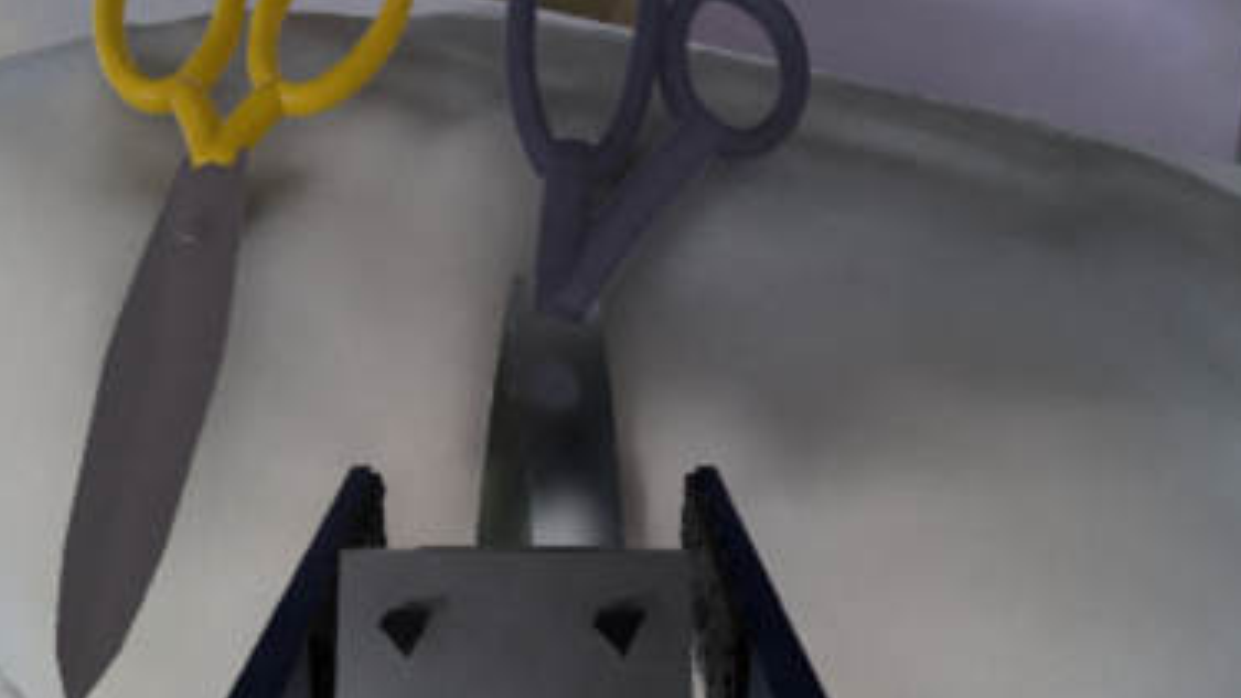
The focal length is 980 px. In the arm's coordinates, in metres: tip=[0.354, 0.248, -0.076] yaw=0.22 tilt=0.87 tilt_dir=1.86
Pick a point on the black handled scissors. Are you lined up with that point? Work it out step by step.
Black handled scissors: at (551, 332)
Spot straight below the gripper: (542, 564)
Gap right in the image ~ 0.002 m
Gap up in the image ~ 0.051 m
Image right, in the arm's axes = (cos(yaw), sin(yaw)) = (cos(0.22), sin(0.22)) = (0.976, 0.218)
Image up, in the arm's axes = (-sin(yaw), cos(yaw)) = (-0.218, 0.976)
Move = gap right * image right + gap up * image up = 0.002 * (0.976, 0.218) + 0.051 * (-0.218, 0.976) = (-0.009, 0.050) m
New position = tip + move = (0.354, 0.248) + (-0.009, 0.050) = (0.345, 0.298) m
Length of the move = sqrt((-0.009)**2 + 0.050**2) = 0.051 m
Lined up (within 0.02 m)? 0.051 >= 0.02, so no
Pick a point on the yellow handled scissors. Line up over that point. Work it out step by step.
Yellow handled scissors: at (190, 329)
Spot straight below the gripper: (542, 564)
Gap right in the image ~ -0.080 m
Gap up in the image ~ 0.053 m
Image right, in the arm's axes = (cos(yaw), sin(yaw)) = (cos(0.22), sin(0.22)) = (0.976, 0.218)
Image up, in the arm's axes = (-sin(yaw), cos(yaw)) = (-0.218, 0.976)
Move = gap right * image right + gap up * image up = -0.080 * (0.976, 0.218) + 0.053 * (-0.218, 0.976) = (-0.090, 0.034) m
New position = tip + move = (0.354, 0.248) + (-0.090, 0.034) = (0.264, 0.282) m
Length of the move = sqrt((-0.090)**2 + 0.034**2) = 0.096 m
Already lined up (within 0.02 m)? 0.096 >= 0.02, so no
